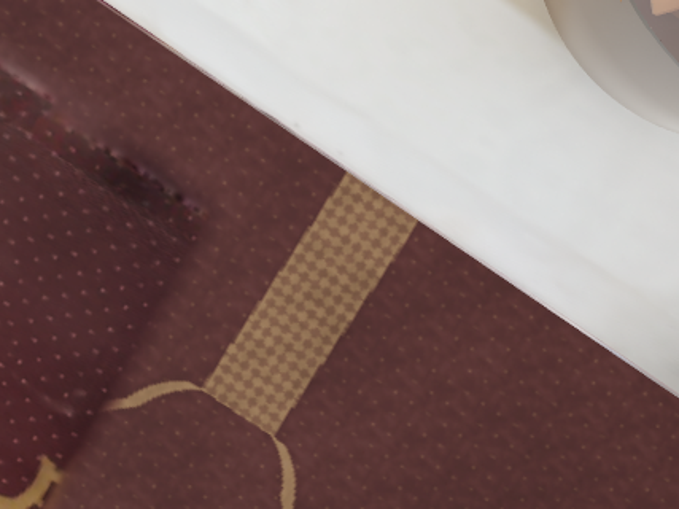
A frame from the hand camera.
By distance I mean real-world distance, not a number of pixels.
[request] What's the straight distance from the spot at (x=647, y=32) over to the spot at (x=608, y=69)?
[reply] 2.8 inches
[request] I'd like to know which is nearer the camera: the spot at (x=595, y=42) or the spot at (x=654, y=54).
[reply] The spot at (x=654, y=54)
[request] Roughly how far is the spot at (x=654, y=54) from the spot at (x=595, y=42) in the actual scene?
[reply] 2.0 inches
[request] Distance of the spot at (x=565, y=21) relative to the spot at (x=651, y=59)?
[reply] 2.9 inches
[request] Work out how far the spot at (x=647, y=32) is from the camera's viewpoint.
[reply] 9.8 inches
